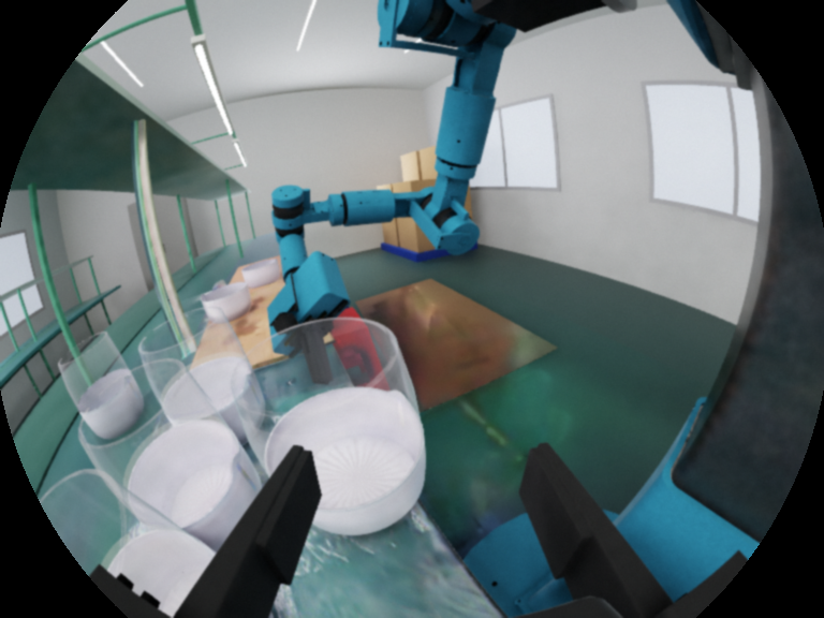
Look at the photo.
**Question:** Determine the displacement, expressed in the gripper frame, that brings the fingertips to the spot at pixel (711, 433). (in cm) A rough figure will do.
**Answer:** right: 19, down: 3, forward: 1

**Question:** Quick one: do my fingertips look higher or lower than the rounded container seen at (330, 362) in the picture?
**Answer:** lower

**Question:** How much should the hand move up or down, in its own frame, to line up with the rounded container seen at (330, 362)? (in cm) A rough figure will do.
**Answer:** down: 4

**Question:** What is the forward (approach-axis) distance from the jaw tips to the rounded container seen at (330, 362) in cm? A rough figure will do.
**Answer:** 22

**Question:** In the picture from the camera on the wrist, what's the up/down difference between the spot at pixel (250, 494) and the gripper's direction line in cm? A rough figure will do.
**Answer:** down: 15

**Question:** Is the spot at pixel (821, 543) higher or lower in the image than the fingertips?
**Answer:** lower

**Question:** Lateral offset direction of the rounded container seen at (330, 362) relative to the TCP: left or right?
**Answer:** left

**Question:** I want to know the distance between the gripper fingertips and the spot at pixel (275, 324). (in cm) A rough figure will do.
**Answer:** 32

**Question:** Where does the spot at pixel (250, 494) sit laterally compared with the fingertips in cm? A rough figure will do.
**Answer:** left: 17

